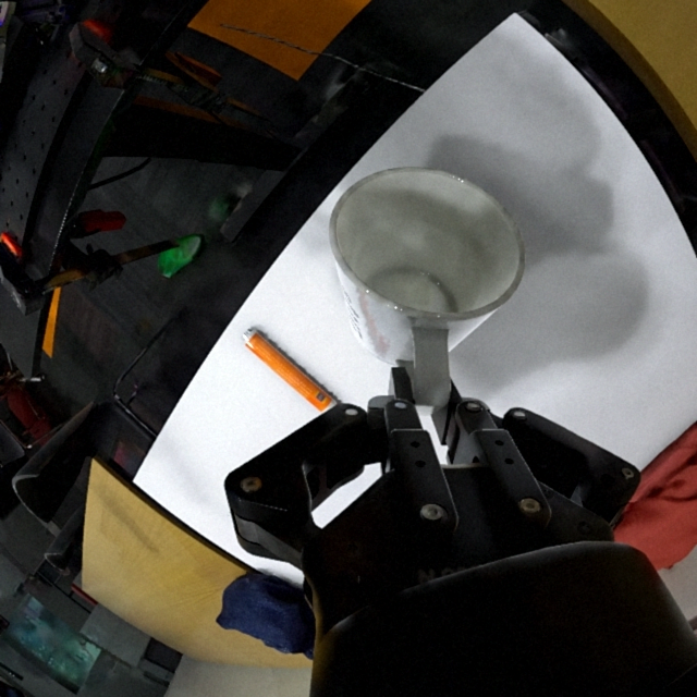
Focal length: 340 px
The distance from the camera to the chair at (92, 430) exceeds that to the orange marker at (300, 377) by 574 millimetres.
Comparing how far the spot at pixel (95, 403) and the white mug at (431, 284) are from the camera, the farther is the spot at pixel (95, 403).
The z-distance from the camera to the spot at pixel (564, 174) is 200 millimetres.
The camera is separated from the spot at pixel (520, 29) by 155 millimetres.
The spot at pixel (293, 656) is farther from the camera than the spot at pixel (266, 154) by 171 millimetres.
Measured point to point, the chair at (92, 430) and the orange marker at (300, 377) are 1001 millimetres apart.
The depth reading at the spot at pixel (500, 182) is 214 millimetres.
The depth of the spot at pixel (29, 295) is 205 millimetres.
